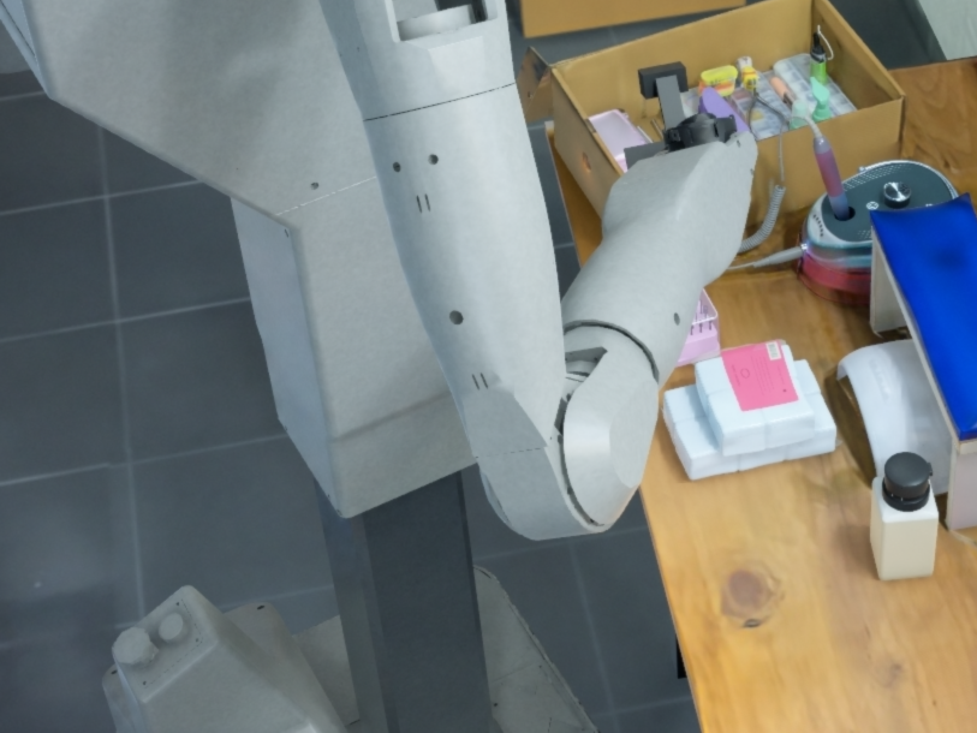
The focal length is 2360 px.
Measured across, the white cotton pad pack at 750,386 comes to 10 cm.
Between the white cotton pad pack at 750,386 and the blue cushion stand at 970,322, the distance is 23 cm.
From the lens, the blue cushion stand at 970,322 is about 223 cm away.
